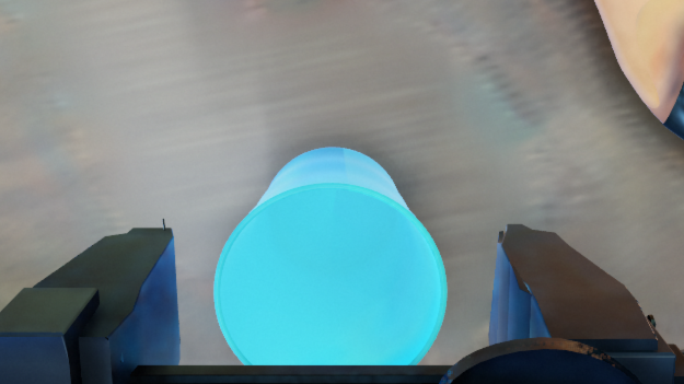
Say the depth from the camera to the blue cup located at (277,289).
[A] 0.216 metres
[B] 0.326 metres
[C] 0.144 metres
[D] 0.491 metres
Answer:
[A] 0.216 metres
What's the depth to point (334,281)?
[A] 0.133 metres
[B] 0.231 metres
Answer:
[B] 0.231 metres
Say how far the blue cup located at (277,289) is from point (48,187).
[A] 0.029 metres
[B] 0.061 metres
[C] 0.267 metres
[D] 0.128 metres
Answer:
[B] 0.061 metres
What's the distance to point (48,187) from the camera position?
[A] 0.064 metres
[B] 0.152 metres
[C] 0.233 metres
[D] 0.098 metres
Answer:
[C] 0.233 metres
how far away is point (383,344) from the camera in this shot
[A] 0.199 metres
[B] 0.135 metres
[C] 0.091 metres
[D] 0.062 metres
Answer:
[A] 0.199 metres
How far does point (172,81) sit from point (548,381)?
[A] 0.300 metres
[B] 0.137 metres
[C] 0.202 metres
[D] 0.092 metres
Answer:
[B] 0.137 metres
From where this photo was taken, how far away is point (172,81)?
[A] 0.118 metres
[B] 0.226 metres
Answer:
[B] 0.226 metres
